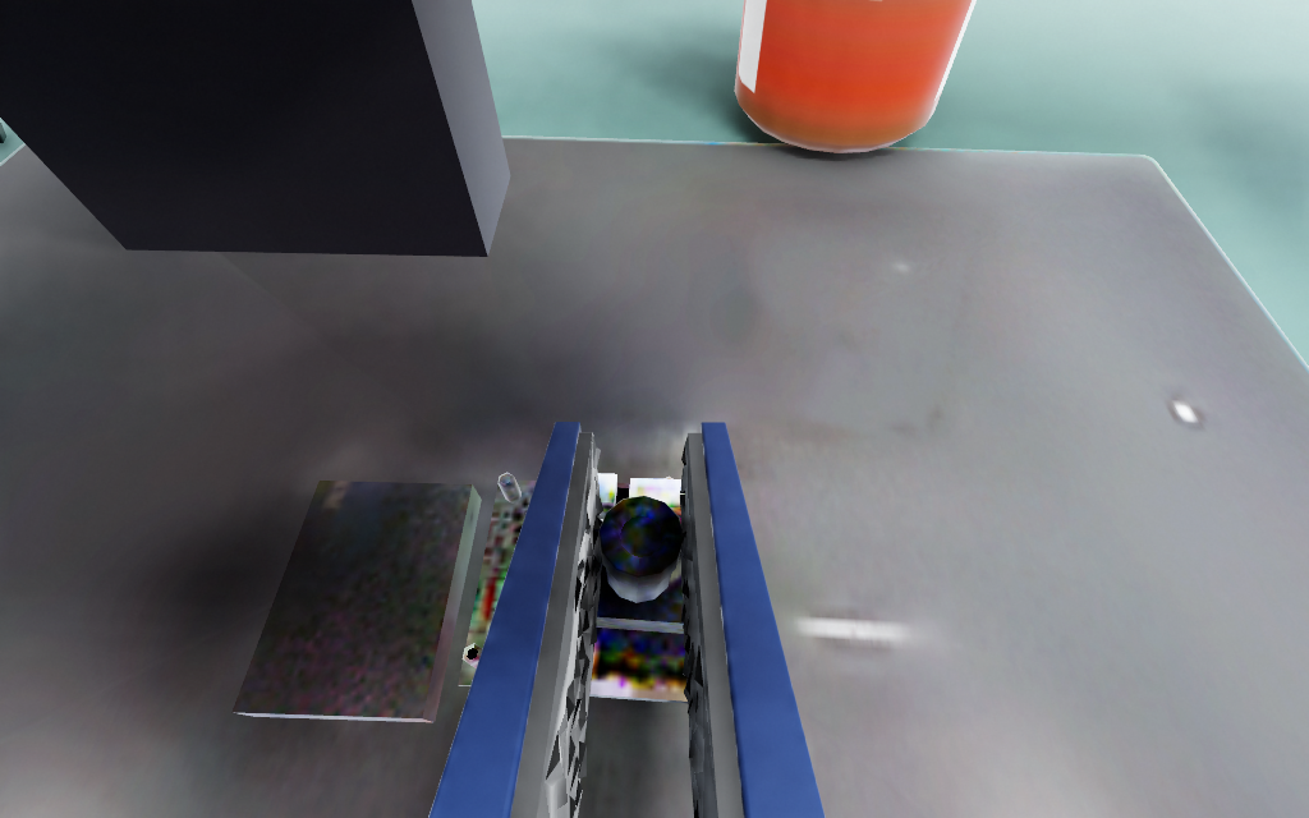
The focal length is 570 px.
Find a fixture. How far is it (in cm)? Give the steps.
Position in the image: (345, 584)
Edge pixels: (333, 719), (383, 482)
Size in pixels = √((383 - 333)² + (719 - 482)²) = 242 px
Real size ≈ 4.4 cm
Depth = focal length · real size / size in pixels = 570 · 4.4 / 242 = 10.4 cm
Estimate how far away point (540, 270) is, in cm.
16.7
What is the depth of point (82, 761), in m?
0.099
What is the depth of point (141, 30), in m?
0.121
